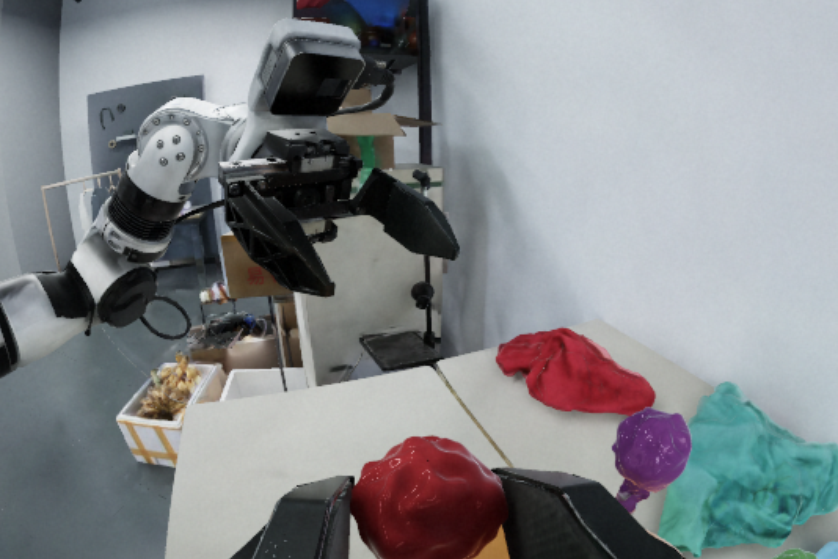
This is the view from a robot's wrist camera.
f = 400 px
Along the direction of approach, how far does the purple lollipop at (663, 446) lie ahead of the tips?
1.5 cm
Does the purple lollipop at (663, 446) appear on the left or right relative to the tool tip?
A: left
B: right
B
